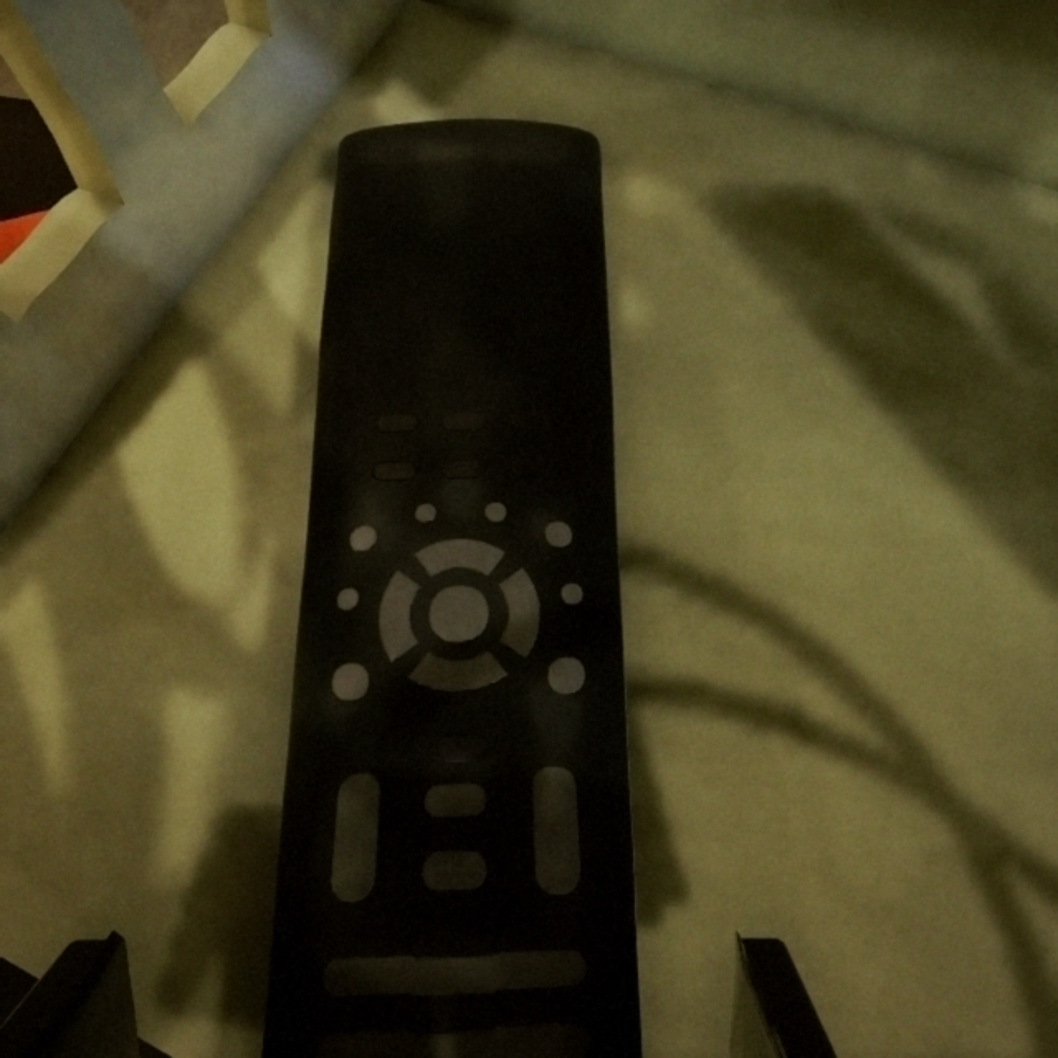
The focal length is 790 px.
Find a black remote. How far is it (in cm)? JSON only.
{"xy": [424, 757], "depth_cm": 12.2}
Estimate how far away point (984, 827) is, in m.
0.145
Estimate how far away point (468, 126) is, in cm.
18.5
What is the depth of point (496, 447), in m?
0.145
